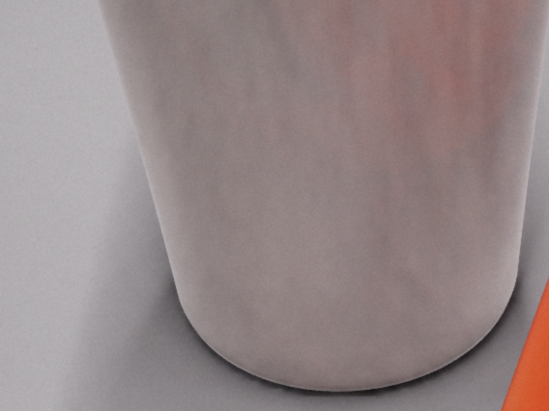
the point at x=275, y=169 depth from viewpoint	38 cm
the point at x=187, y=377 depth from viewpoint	43 cm
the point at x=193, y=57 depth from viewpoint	37 cm
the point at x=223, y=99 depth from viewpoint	38 cm
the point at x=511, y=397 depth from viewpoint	35 cm
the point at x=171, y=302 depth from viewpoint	45 cm
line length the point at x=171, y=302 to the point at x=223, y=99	8 cm
